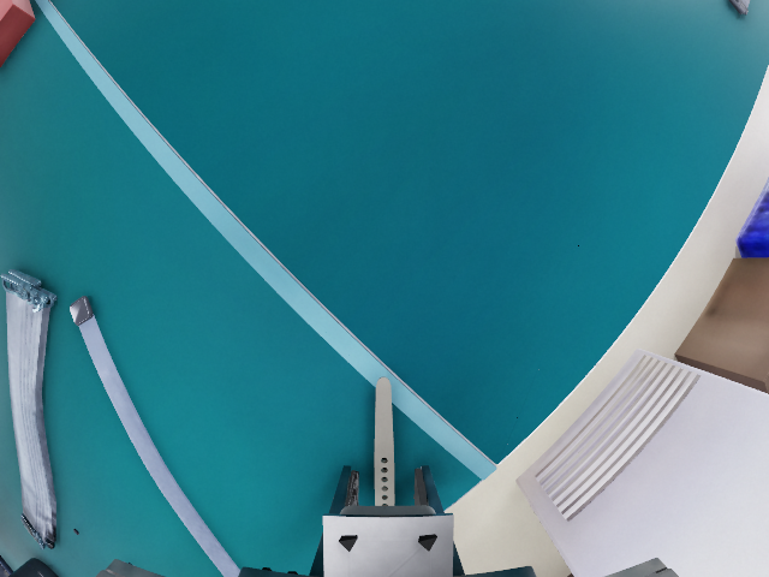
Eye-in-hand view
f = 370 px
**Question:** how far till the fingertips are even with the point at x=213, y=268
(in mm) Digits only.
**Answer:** 8

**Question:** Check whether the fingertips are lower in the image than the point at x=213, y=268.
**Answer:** yes

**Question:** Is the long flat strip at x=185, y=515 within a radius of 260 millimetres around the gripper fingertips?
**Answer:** yes

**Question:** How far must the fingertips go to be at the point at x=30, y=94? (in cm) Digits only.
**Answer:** 36.4

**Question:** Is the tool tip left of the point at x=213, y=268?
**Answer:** no

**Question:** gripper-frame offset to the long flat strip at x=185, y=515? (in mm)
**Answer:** 122 left, 42 down and 5 forward

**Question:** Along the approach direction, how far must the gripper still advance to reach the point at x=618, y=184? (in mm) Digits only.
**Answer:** 8

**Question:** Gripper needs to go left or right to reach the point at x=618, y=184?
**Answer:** right

